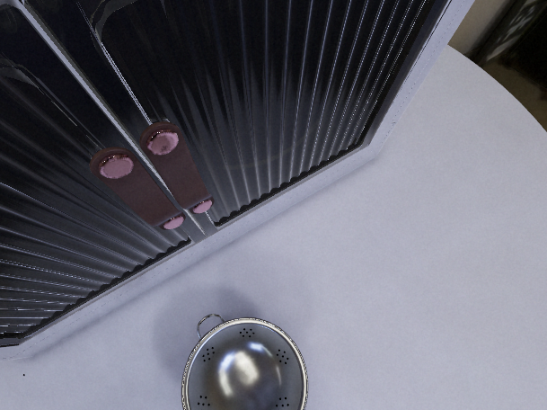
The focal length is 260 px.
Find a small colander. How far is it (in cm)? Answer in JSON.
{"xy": [220, 368], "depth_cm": 24.1}
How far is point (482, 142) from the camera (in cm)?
32.7
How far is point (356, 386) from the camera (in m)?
0.26
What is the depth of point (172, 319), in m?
0.29
